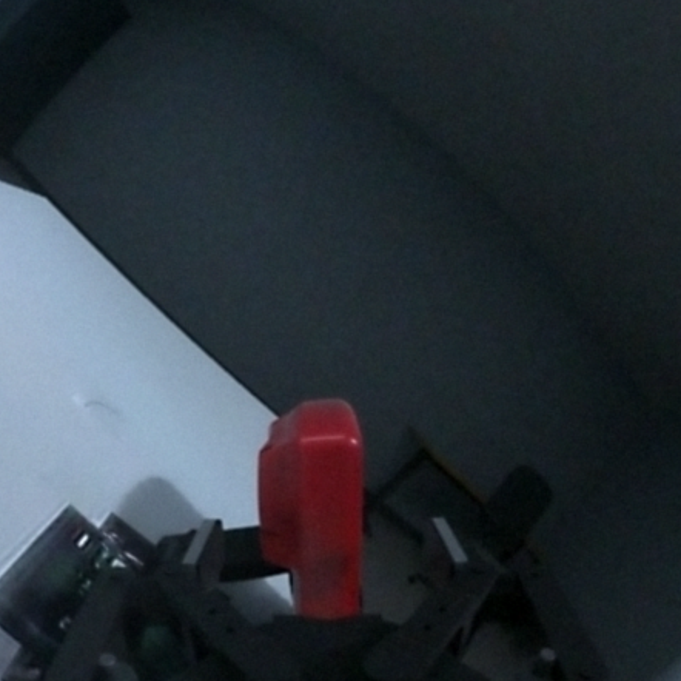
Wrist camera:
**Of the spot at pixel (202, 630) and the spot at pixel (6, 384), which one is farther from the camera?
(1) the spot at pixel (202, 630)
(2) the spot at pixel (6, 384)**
(2) the spot at pixel (6, 384)

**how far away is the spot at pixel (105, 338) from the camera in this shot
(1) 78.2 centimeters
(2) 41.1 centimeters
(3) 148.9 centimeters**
(2) 41.1 centimeters

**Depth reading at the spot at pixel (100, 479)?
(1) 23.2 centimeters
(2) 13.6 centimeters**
(1) 23.2 centimeters

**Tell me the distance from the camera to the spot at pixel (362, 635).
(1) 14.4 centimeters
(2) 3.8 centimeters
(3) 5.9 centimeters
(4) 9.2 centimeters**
(4) 9.2 centimeters

